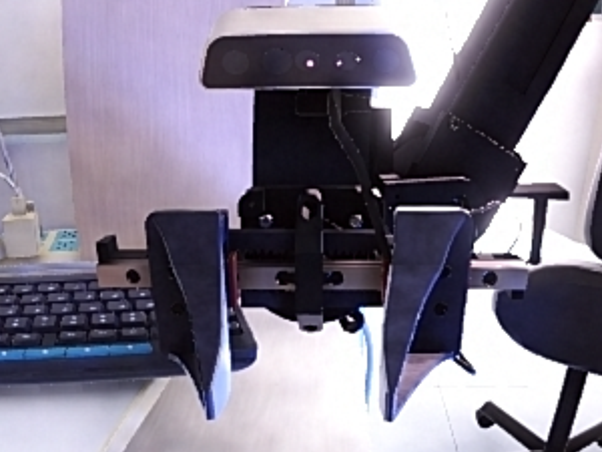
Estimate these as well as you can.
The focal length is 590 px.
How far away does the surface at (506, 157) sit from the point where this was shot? Looks like 12.1 in.
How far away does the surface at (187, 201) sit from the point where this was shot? Looks like 21.5 in.
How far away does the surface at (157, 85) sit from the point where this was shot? Looks like 20.1 in.
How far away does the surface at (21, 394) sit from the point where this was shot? Looks like 11.9 in.
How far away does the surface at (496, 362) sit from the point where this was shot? Looks like 73.8 in.
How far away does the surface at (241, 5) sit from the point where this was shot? Looks like 19.3 in.
